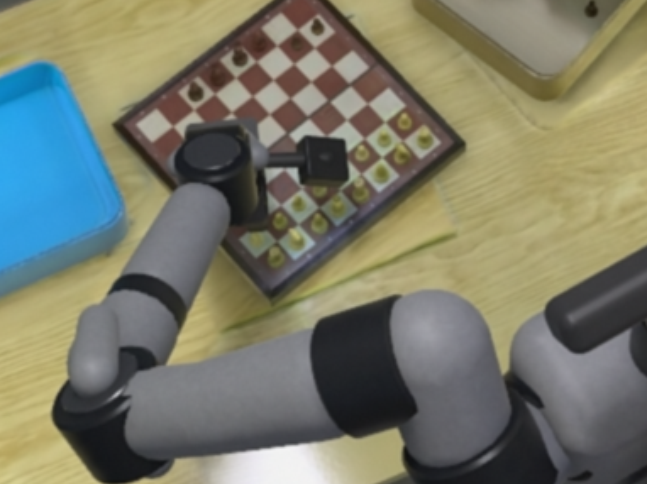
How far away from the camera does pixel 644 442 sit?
171.2 centimetres

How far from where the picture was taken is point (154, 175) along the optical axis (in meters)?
2.30

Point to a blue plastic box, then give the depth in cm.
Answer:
(11, 198), 230.3 cm

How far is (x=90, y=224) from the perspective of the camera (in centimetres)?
228.8

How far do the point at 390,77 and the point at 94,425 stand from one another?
0.67m

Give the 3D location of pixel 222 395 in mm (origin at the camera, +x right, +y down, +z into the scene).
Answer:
(-70, 107, 1700)

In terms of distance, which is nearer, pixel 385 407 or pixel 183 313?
pixel 385 407

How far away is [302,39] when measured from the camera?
2.32 meters

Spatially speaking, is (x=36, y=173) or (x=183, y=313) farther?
(x=36, y=173)

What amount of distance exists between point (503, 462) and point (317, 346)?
0.15 metres

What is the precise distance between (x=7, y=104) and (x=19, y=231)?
132 millimetres

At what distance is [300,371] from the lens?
65.59 inches

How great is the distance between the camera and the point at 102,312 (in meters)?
1.83

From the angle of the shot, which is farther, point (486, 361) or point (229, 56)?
point (229, 56)

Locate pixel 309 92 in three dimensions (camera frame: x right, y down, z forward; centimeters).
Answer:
(-1.4, -14.2, 230.6)

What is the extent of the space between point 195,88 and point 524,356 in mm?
678

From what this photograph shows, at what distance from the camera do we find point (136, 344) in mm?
1836

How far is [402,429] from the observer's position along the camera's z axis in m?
1.68
